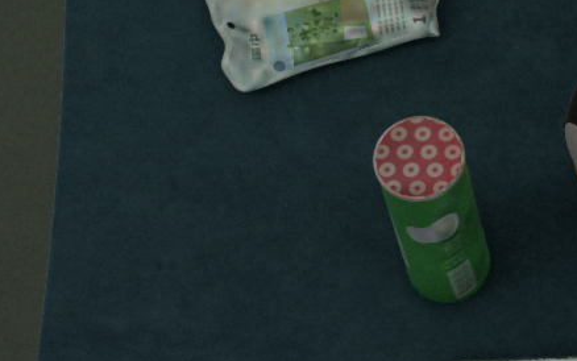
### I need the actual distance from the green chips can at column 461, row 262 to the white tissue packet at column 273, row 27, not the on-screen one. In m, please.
0.29 m.

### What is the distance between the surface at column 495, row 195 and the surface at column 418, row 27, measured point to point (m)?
0.16 m.

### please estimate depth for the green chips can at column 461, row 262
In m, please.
2.65 m.

